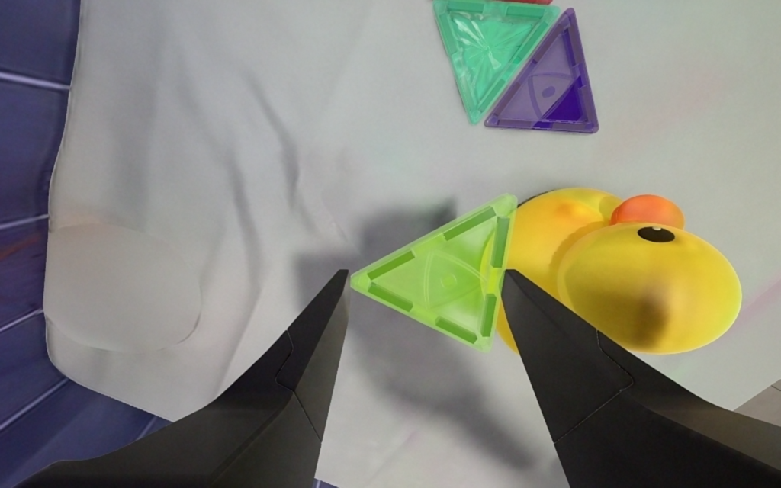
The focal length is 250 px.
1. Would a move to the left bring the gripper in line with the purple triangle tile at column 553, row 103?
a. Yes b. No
b.
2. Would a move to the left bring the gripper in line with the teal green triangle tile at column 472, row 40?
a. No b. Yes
a.
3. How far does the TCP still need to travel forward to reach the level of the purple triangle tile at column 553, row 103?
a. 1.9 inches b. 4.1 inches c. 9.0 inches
b.
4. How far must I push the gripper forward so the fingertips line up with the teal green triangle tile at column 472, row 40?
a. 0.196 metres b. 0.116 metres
b.
